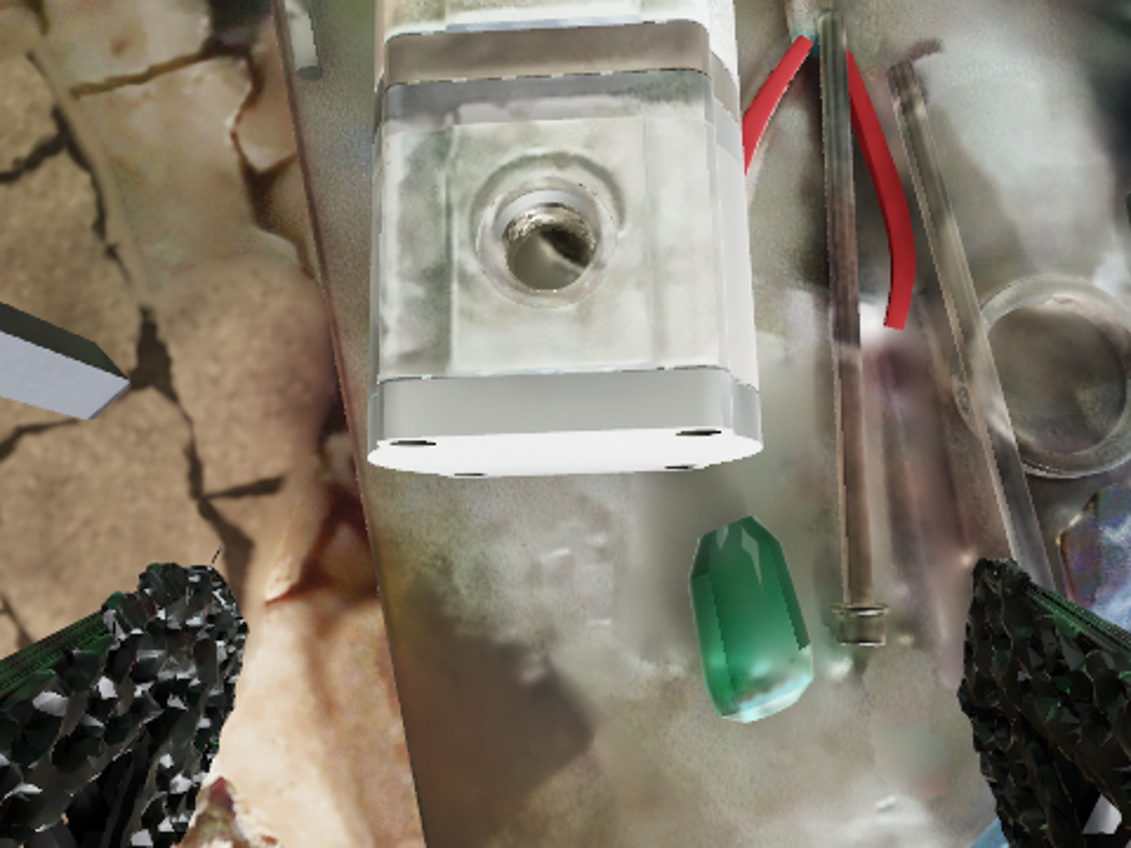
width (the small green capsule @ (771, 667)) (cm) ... 3
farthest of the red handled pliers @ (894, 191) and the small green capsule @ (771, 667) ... red handled pliers
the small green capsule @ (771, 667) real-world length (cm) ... 5
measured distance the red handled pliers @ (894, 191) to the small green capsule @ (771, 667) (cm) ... 16
